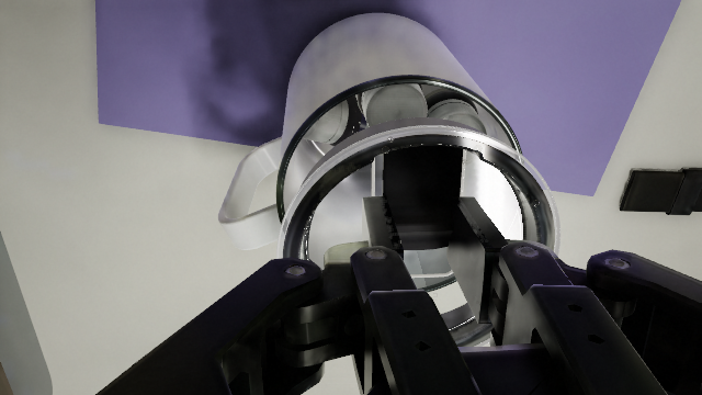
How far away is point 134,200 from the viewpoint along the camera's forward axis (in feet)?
0.979

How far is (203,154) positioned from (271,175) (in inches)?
1.42

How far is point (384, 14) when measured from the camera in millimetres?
250

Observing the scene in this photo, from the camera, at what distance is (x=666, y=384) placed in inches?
4.74

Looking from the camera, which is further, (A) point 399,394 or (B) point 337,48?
(B) point 337,48

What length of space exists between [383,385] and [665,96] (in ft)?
0.863

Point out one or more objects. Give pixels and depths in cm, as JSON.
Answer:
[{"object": "white cup", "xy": [355, 51], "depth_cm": 20.3}]

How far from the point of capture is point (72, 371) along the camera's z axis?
0.354m

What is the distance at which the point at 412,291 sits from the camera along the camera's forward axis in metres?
0.105

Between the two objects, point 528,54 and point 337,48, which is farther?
point 528,54

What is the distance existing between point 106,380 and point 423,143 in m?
0.302

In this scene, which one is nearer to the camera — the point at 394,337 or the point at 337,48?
the point at 394,337

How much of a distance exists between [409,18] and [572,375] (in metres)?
0.204

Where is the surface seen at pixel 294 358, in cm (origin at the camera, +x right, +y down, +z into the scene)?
(-1.2, 3.5, 12.2)

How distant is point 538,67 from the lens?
0.273 m

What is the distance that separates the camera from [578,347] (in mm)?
89

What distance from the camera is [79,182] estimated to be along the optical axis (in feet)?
0.956

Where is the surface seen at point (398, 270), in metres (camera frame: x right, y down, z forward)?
(0.010, 0.015, 0.120)
